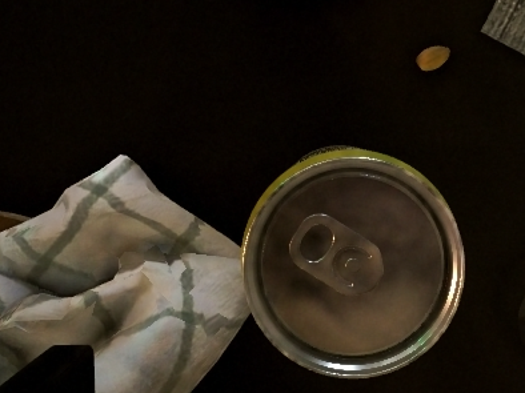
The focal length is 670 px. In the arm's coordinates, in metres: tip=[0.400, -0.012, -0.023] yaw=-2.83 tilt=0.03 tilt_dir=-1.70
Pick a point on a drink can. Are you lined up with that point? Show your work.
Drink can: pixel (367, 284)
Where the gripper would land: (325, 330)
Offset right in the picture ≈ 0.010 m
Offset up in the picture ≈ 0.011 m
Picture right, in the arm's axes = (cos(yaw), sin(yaw)) = (cos(-2.83), sin(-2.83)) = (-0.952, -0.307)
Picture up, in the arm's axes = (-sin(yaw), cos(yaw)) = (0.307, -0.952)
Move = offset right × picture right + offset up × picture up = 0.010 × (-0.952, -0.307) + 0.011 × (0.307, -0.952) = (-0.006, -0.014) m
Target = tip + move = (0.400, -0.012) + (-0.006, -0.014) = (0.394, -0.026) m
Length of the move = √((-0.006)² + (-0.014)²) = 0.015 m
Lined up (within 0.02 m)? 0.015 < 0.02, so yes
